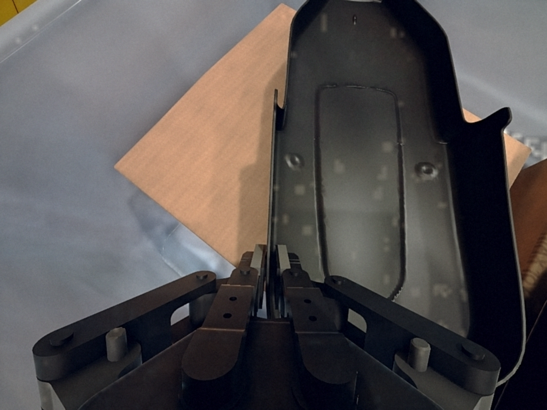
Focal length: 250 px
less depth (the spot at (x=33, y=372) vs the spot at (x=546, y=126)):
the spot at (x=33, y=372)
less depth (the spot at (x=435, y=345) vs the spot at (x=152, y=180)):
the spot at (x=435, y=345)
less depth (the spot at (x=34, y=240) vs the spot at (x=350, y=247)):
the spot at (x=350, y=247)
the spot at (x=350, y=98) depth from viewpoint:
21.0 cm
